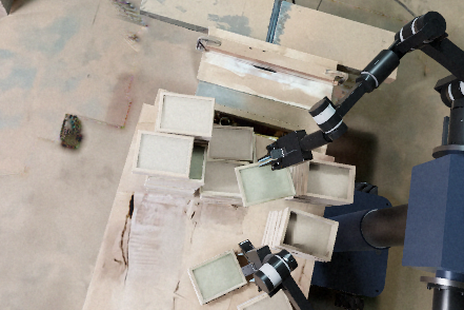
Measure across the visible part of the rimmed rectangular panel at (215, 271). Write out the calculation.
Actual span ~ 13.4 cm
Edge pixels: (209, 258), (225, 294)
Apparent span = sqrt((225 - 209)**2 + (294 - 258)**2) = 39 px
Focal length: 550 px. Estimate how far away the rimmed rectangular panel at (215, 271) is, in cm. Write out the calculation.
Distance from the camera = focal length * actual span / apparent span = 550 * 13.4 / 39 = 189.0 cm
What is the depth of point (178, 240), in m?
2.033
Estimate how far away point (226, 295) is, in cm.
200.5
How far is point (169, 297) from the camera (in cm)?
197.7
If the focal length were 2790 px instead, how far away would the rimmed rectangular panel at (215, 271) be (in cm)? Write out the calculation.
Distance from the camera = focal length * actual span / apparent span = 2790 * 13.4 / 39 = 958.6 cm
